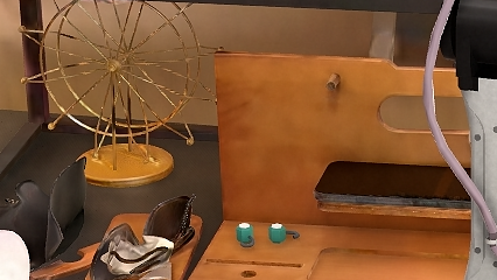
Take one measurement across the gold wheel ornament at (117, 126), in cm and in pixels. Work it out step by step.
Actual size ≈ 15.6 cm
Opposite edges: (114, 186), (122, 29)
Apparent size = √((122 − 114)² + (186 − 29)²) = 157 px
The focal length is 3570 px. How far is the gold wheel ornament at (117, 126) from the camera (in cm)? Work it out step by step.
Depth = focal length × actual size / apparent size = 3570 × 15.6 / 157 = 354.7 cm
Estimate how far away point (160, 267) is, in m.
3.283
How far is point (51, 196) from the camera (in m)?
3.304
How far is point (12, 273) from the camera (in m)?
3.266
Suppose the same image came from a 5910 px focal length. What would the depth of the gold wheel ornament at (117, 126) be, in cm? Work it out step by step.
Depth = focal length × actual size / apparent size = 5910 × 15.6 / 157 = 587.2 cm
